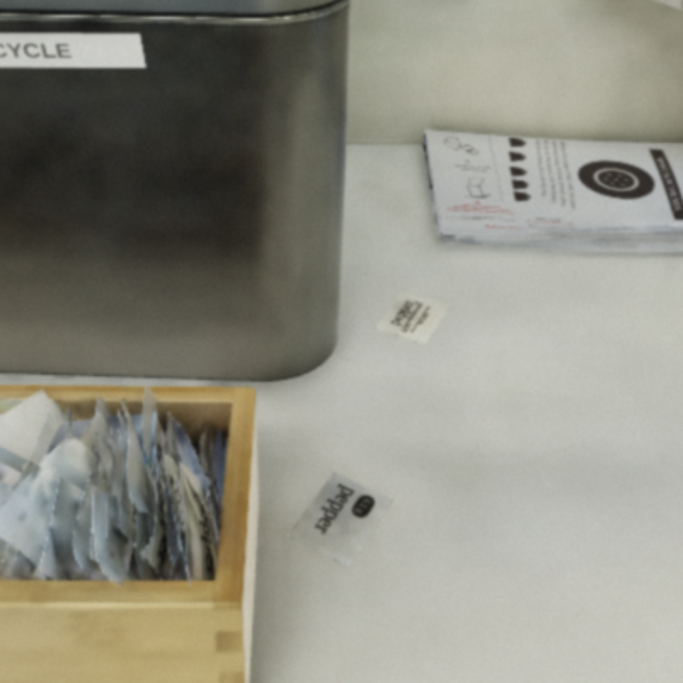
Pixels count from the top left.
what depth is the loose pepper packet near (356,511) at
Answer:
Looks like 0.340 m.
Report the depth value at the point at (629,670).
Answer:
About 0.295 m.
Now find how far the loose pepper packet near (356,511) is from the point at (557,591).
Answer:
It's about 0.078 m.
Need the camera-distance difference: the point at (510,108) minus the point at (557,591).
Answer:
The point at (510,108) is 0.265 m farther back.
